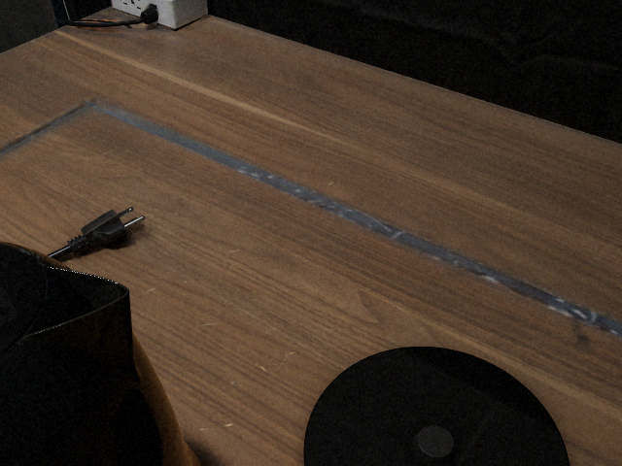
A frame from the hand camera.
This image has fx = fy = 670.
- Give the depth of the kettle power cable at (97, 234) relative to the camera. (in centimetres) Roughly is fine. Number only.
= 61
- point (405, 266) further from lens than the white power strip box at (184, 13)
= No.
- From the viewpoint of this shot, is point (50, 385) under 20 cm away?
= No.
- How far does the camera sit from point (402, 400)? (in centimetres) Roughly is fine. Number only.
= 48
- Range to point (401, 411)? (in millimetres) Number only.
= 471
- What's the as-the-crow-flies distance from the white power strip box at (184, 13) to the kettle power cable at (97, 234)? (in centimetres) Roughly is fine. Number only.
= 48
